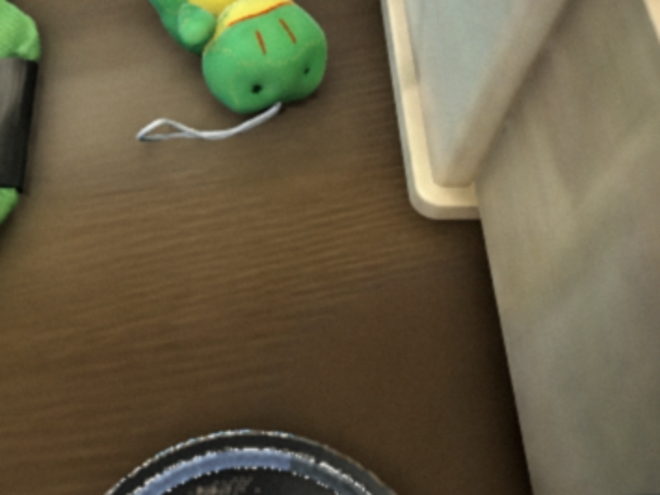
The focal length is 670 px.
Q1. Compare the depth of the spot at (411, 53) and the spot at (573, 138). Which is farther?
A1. spot at (411, 53)

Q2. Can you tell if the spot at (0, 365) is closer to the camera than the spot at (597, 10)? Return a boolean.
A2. false

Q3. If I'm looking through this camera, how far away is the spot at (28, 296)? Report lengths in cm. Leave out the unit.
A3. 18

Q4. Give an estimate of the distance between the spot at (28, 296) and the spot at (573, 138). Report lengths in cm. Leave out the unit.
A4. 15

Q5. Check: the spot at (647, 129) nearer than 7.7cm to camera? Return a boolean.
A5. false

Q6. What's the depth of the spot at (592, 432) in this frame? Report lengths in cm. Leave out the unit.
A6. 14

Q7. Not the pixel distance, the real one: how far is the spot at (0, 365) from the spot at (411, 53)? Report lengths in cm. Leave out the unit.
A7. 16

